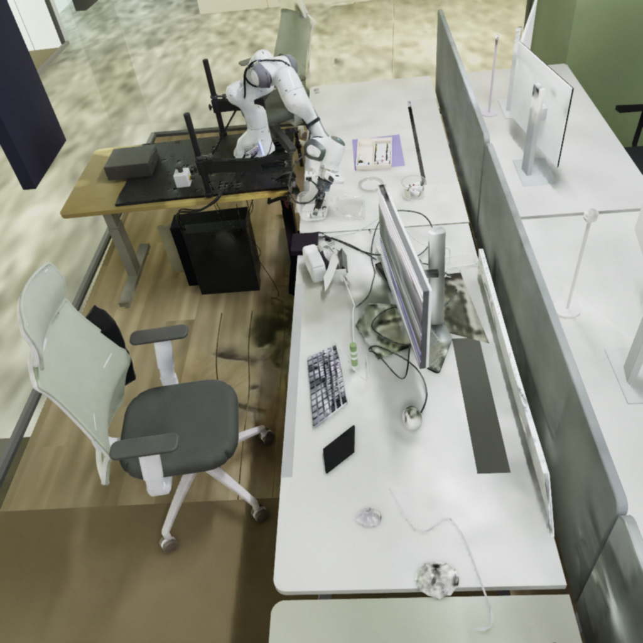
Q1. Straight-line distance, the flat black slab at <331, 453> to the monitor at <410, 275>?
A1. 0.60 m.

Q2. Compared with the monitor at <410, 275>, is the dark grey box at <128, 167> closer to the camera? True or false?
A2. False.

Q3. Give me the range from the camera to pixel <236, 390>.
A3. 3.09 m.

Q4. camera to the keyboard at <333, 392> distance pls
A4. 2.07 m.

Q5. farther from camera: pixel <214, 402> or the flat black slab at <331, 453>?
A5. Pixel <214, 402>.

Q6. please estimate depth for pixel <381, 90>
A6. 3.76 m.

